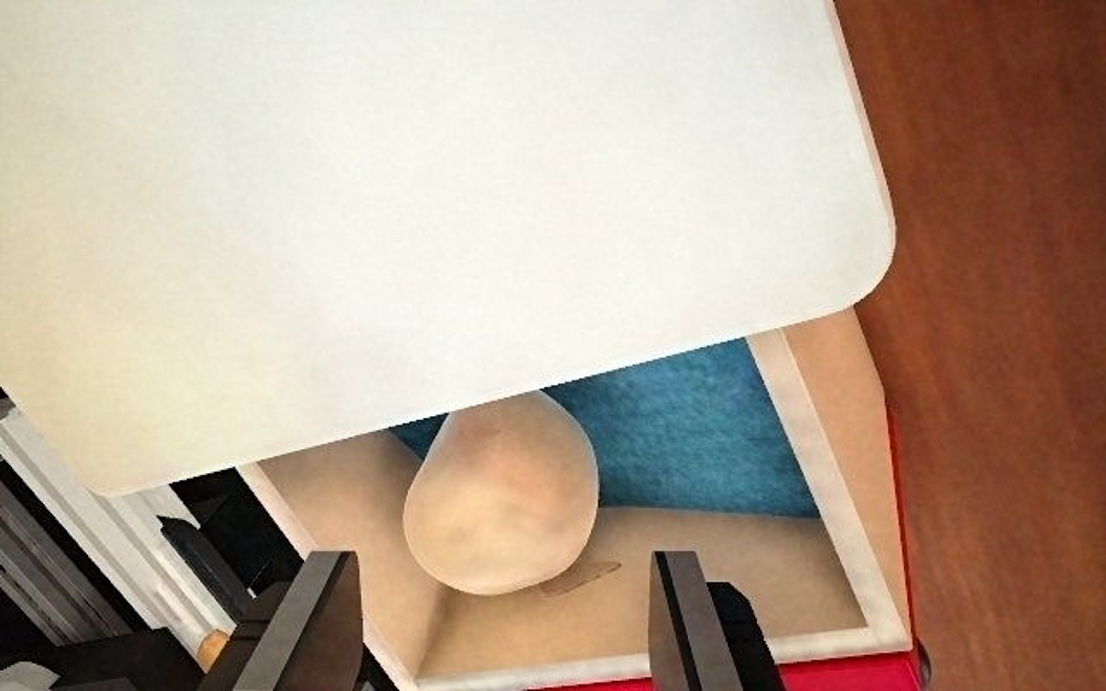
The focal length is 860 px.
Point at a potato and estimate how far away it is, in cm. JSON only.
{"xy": [479, 515], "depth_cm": 17.0}
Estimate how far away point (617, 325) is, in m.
0.113
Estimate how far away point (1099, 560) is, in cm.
22.9
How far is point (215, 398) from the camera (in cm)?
13.9
